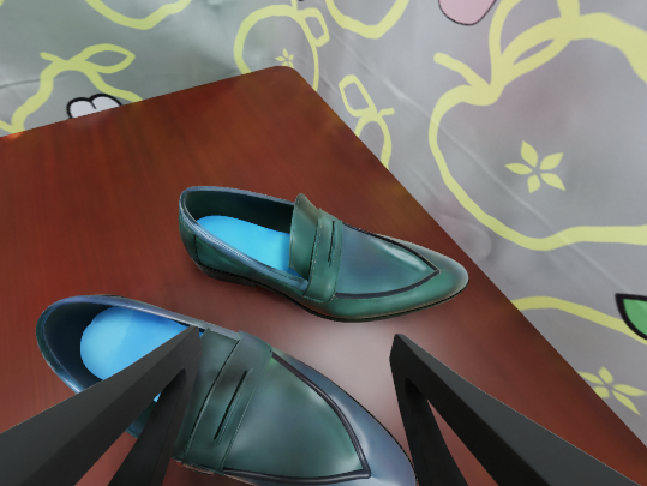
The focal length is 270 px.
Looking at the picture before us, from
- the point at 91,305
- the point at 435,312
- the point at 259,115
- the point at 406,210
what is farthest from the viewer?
the point at 259,115

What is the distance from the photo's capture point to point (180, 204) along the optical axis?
222 millimetres

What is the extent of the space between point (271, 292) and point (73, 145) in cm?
38.5

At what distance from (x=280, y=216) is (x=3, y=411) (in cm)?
31.7

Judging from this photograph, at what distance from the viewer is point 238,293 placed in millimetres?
301

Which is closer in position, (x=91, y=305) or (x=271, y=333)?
(x=91, y=305)

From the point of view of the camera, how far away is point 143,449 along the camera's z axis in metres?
0.073

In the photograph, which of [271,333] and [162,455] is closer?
[162,455]

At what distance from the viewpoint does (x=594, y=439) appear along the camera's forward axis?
0.949 feet

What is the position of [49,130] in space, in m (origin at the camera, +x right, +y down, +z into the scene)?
(-0.434, -0.179, 0.373)

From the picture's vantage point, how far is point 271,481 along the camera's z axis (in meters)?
0.195

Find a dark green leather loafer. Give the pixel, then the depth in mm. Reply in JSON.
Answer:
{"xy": [415, 275], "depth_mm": 289}

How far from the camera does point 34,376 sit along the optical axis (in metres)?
0.232

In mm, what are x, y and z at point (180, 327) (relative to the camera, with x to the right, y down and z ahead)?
(-140, 81, 246)

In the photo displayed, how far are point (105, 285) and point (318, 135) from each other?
368 millimetres

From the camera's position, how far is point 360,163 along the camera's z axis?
424 mm

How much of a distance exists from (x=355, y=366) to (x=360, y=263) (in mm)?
107

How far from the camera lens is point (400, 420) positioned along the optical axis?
268mm
